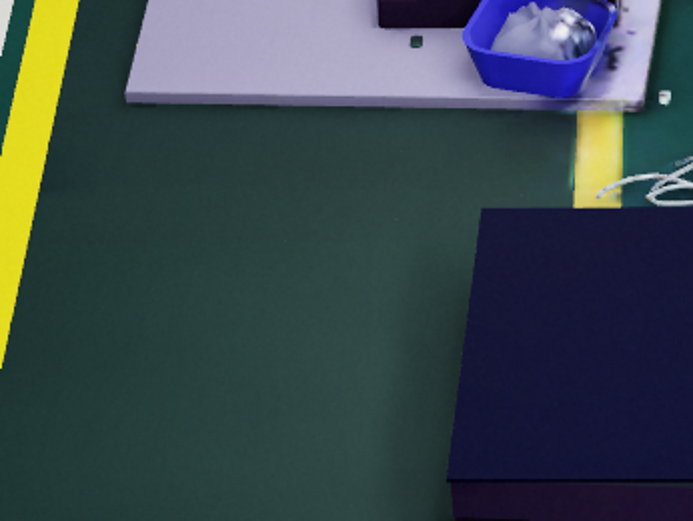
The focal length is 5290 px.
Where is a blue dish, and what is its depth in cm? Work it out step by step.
Position in the image: (537, 81)
Endpoints: (462, 30), (602, 51)
Apparent size = sqrt((602 - 462)^2 + (51 - 30)^2) = 142 px
Actual size: about 11.6 cm
Depth = focal length * actual size / apparent size = 5290 * 11.6 / 142 = 432.1 cm
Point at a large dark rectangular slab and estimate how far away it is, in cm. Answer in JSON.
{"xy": [607, 361], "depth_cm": 383.1}
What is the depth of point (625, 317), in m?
3.876
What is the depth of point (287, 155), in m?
4.188
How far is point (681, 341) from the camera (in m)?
3.849
